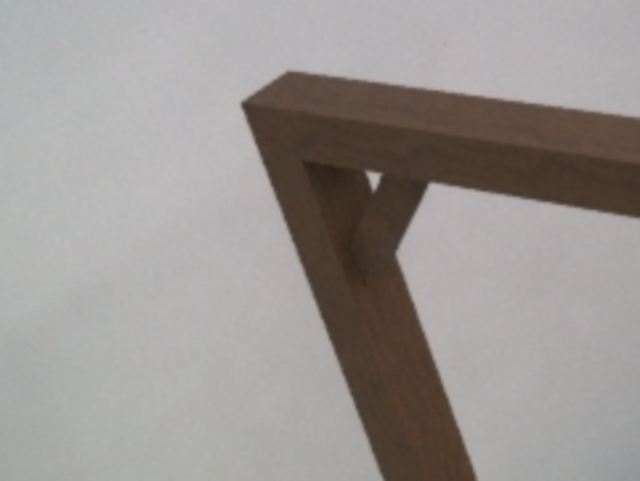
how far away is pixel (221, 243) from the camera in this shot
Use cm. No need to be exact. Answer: around 133cm
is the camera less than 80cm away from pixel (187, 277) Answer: no
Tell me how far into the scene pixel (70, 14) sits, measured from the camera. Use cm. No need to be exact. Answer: around 126cm
